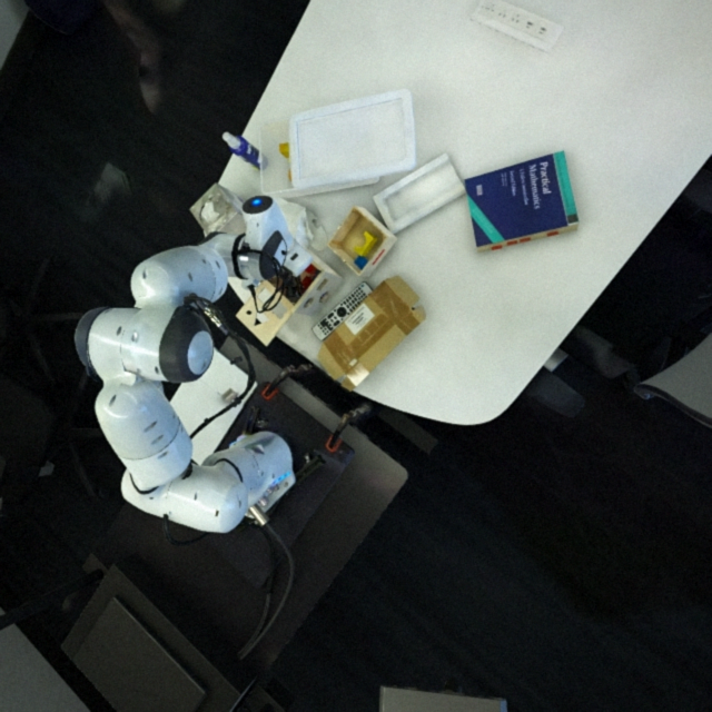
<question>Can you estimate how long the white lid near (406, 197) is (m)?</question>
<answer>0.22 m</answer>
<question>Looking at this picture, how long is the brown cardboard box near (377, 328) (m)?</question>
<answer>0.32 m</answer>
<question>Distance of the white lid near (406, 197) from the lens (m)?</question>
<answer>1.37 m</answer>
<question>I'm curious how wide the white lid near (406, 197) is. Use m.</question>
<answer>0.12 m</answer>
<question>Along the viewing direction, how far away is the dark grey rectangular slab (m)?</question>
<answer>1.35 m</answer>
